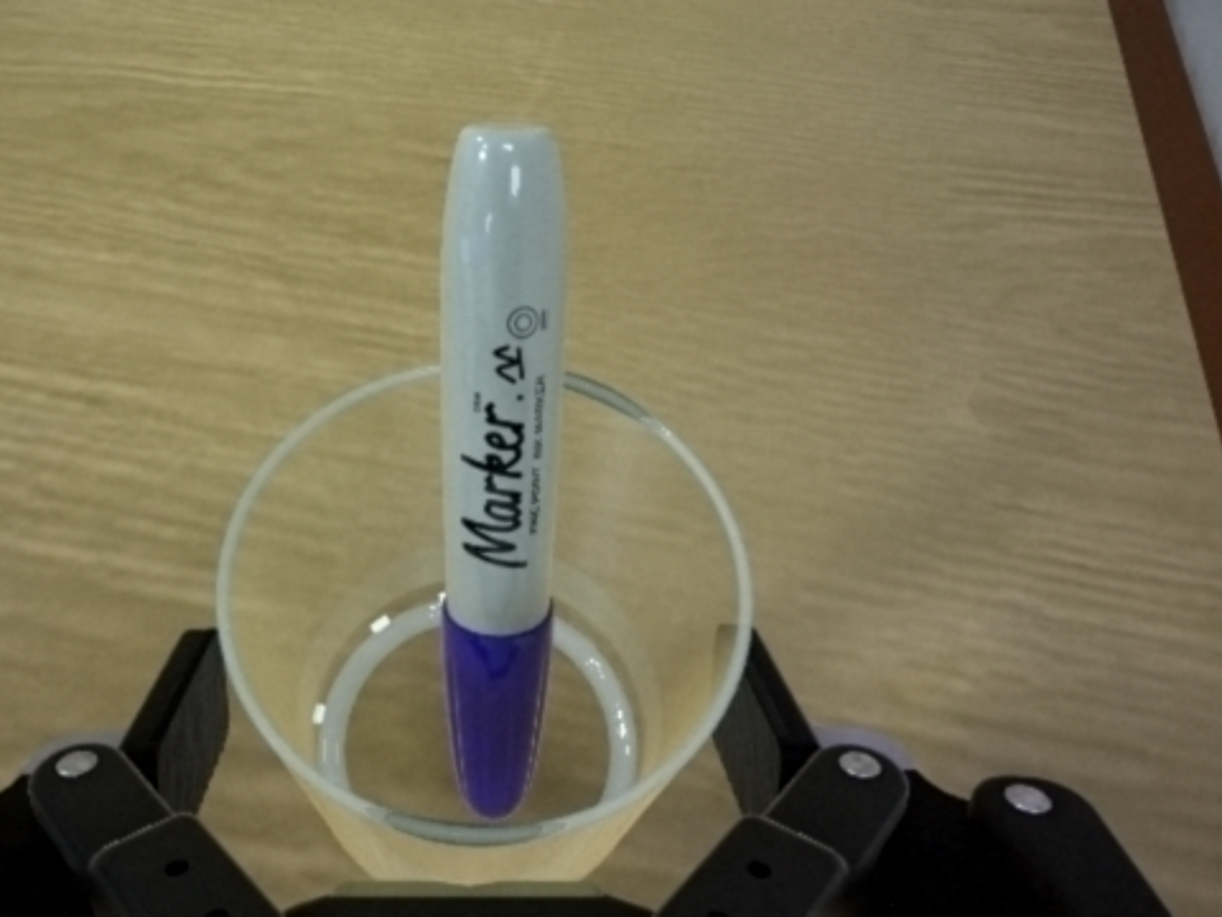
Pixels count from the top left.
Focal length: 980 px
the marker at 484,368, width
1.9 cm
